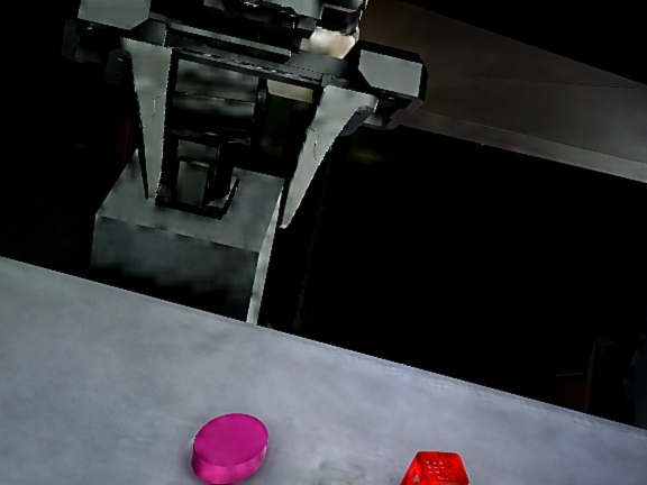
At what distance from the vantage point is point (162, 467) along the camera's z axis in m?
0.730

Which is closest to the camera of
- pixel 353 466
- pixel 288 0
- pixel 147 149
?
pixel 288 0

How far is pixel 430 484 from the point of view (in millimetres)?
710

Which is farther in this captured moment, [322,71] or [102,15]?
[322,71]

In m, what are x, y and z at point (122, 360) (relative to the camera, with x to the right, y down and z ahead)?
(-0.138, 0.082, 0.814)

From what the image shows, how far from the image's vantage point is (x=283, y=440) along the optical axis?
2.542ft

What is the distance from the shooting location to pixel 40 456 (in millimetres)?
718

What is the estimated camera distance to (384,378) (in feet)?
2.805

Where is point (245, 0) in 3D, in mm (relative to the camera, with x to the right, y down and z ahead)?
(-36, -112, 548)

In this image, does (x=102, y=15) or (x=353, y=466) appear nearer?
(x=102, y=15)

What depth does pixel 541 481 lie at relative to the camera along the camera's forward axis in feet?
2.595

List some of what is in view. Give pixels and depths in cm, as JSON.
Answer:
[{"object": "magenta disc", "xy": [239, 441], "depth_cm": 74.2}]

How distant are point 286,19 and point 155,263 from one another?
431 mm

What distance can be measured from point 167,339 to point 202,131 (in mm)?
212

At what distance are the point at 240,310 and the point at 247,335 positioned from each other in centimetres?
13.8

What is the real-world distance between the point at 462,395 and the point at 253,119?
279 mm

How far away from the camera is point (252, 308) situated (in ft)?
3.438

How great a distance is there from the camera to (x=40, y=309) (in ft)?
2.778
